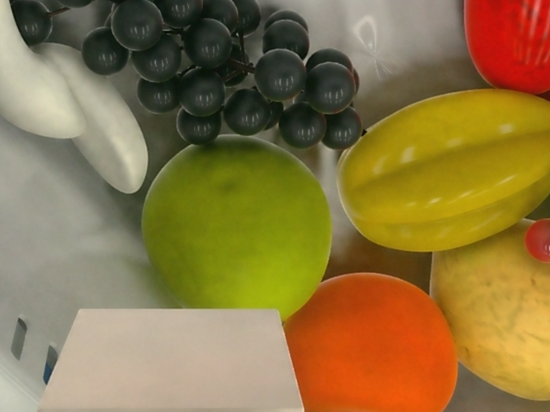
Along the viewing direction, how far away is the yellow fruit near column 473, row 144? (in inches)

13.5

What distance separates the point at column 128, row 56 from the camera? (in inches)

12.2

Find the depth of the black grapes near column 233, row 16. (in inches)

12.3

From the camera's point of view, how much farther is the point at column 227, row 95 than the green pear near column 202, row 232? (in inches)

2.0

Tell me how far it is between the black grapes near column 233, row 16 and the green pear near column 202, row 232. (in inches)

2.9

